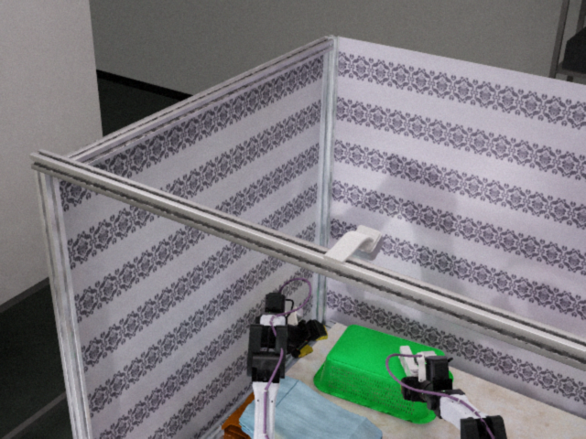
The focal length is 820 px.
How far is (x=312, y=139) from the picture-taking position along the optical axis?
7.758ft

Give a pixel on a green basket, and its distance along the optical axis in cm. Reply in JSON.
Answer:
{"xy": [363, 354], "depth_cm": 239.1}

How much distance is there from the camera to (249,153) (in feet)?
6.886

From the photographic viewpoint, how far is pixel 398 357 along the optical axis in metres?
2.376

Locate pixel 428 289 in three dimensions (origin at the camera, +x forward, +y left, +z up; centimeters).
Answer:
(113.3, -18.7, -9.7)

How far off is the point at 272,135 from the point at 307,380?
0.758 meters

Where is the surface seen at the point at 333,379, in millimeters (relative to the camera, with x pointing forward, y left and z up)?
(2444, -122, -478)

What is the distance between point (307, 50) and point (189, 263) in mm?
636

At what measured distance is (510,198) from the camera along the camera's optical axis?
86.20 inches

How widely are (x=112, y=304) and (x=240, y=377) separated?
28.06 inches

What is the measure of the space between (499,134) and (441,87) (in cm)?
19.6

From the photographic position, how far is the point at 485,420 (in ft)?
5.837

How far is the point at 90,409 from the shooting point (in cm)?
183.8

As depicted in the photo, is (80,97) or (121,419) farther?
(80,97)

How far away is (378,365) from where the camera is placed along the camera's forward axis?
2.349 m

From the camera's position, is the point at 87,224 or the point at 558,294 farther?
the point at 558,294

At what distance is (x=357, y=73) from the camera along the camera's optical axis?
2272mm

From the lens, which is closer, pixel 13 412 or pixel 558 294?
pixel 558 294
